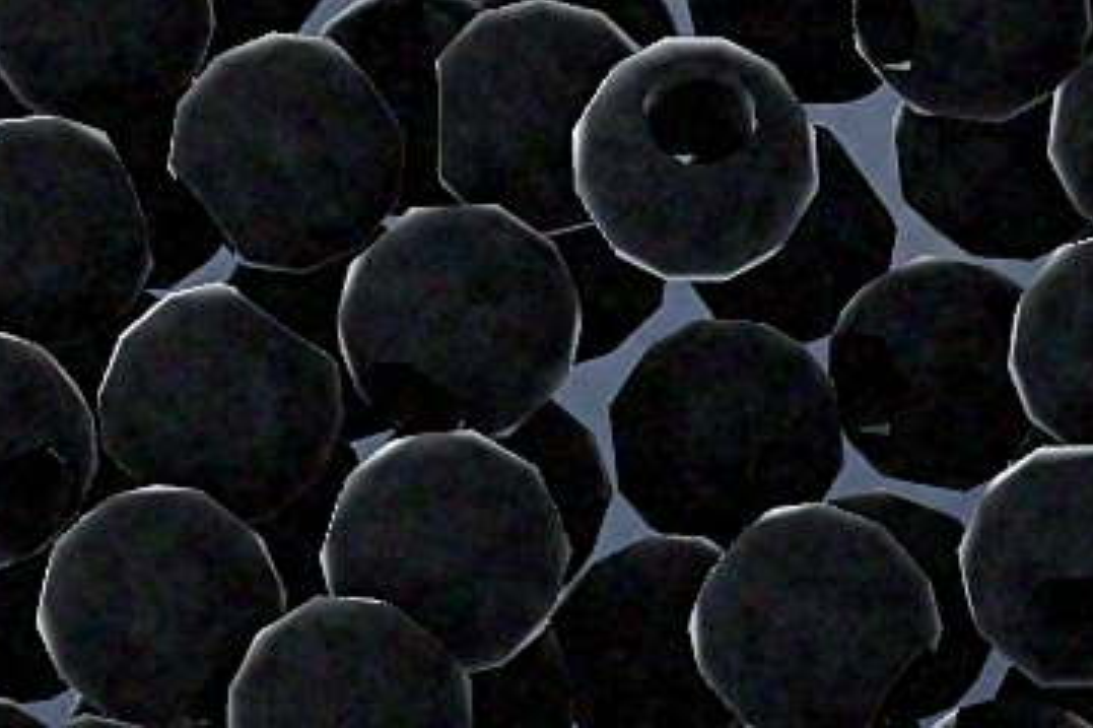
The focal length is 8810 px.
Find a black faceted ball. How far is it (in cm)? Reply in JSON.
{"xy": [738, 205], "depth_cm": 51.0}
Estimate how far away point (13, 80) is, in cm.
53.4
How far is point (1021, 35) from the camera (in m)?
0.53
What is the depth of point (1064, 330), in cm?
51.7
